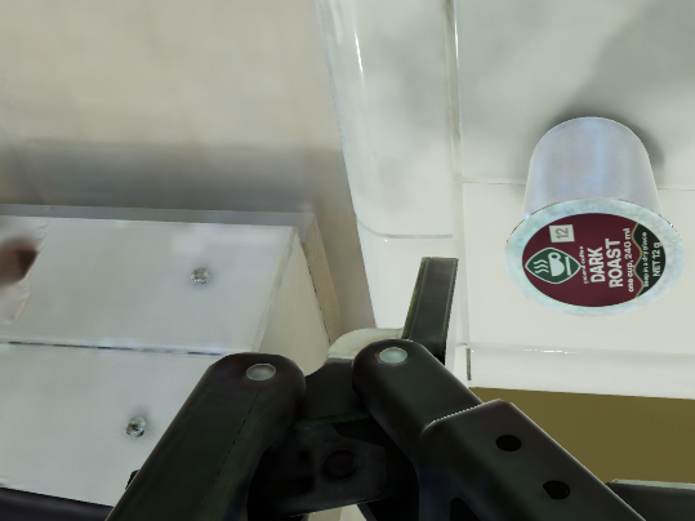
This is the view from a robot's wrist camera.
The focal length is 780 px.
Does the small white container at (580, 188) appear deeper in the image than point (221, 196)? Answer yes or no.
no

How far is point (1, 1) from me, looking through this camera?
It's 142.1 cm away.

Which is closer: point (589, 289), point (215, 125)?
Point (589, 289) is in front.

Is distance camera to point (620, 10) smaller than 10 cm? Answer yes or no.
no

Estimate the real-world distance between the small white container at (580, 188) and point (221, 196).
They're about 152.8 cm apart.

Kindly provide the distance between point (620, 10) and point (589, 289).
8.1 cm

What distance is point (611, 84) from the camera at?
22.3 cm, roughly.

